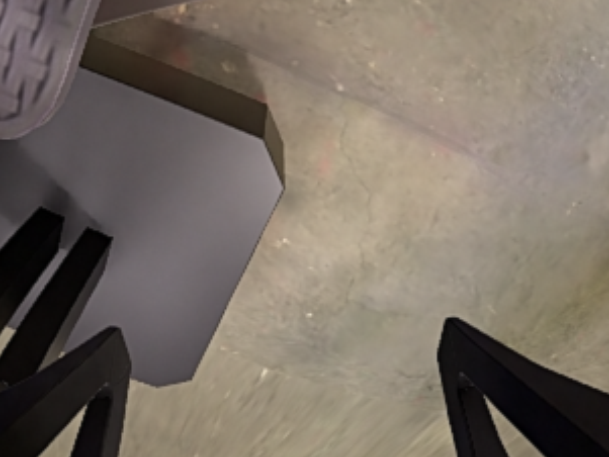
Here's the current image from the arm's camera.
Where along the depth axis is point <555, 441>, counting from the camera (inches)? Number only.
2.3
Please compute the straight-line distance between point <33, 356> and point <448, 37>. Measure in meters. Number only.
0.894
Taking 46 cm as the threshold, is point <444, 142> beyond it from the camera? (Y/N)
Y
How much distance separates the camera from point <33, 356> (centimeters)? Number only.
46.8
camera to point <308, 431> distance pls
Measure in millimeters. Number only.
1402
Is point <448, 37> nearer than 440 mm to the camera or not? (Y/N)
N
